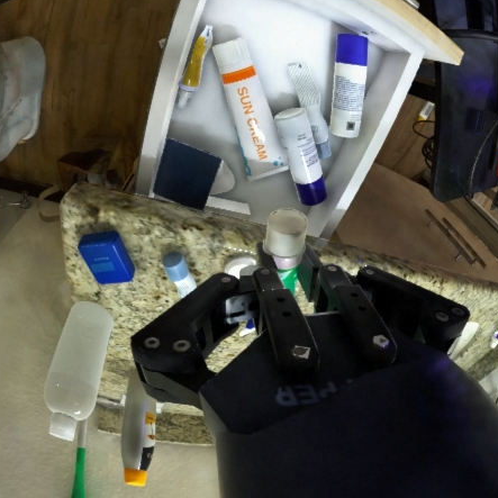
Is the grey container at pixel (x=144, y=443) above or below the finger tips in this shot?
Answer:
below
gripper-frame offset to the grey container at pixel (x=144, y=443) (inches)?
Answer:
6.5 inches left, then 12.6 inches down, then 1.2 inches forward
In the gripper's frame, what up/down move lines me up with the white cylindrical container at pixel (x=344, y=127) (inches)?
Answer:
3.4 inches up
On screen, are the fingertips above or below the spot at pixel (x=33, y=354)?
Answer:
above
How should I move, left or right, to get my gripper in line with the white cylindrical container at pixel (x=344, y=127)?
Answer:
right
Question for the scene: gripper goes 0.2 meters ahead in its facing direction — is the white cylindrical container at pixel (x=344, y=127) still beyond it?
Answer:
no
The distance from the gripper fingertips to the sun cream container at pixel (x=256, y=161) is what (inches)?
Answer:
about 6.8 inches
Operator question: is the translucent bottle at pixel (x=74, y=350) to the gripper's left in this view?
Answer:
yes
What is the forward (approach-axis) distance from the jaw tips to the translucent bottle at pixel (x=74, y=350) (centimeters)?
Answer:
about 2.8 centimeters
